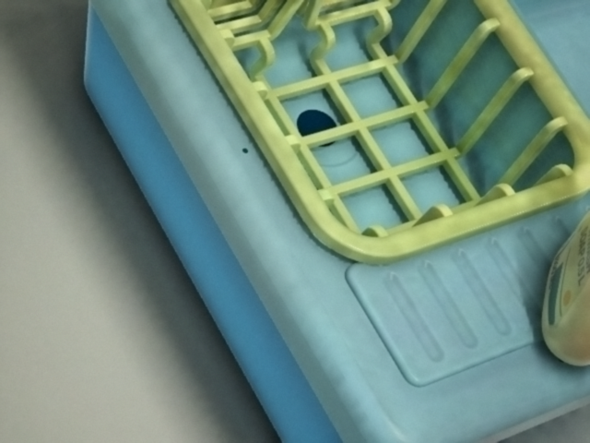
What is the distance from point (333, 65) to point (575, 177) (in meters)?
0.13

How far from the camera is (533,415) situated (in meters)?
0.70

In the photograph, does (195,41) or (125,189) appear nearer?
(195,41)

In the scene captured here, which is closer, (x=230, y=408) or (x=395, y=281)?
(x=395, y=281)

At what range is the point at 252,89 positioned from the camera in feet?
2.36

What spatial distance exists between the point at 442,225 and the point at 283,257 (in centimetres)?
6.3

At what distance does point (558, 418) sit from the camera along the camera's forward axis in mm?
828

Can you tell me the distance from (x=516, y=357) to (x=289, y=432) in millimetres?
104

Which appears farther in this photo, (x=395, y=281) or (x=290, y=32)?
(x=290, y=32)

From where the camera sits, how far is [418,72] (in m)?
0.84

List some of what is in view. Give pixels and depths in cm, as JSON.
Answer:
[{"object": "yellow green dish basket", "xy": [268, 114], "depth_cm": 71.5}]

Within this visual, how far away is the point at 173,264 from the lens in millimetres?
799

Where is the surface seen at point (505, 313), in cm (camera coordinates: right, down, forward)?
(7.7, 3.3, 71.2)

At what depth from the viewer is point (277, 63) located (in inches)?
32.23

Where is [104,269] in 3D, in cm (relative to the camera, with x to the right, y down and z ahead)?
(-7.7, 1.9, 78.6)

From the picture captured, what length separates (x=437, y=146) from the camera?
815mm

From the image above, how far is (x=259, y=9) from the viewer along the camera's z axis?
83.1 cm

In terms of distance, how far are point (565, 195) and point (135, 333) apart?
178 millimetres
